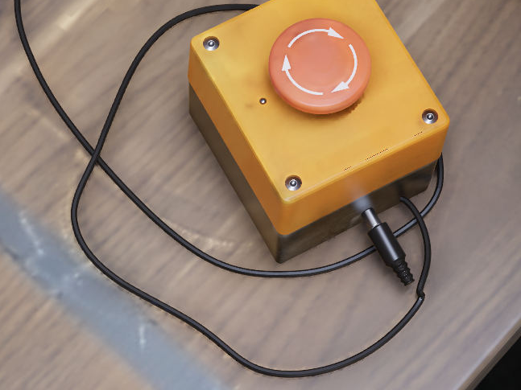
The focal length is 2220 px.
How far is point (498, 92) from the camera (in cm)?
88.7
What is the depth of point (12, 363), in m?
0.850
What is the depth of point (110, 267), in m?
0.864
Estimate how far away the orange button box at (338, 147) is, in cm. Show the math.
Real size ≈ 11.9 cm
Opposite edges: (255, 7), (413, 275)
Size in the image = sqrt((413 - 255)^2 + (275 - 7)^2) = 311 px
Distance = focal length * real size / size in the image = 2220 * 11.9 / 311 = 84.9 cm
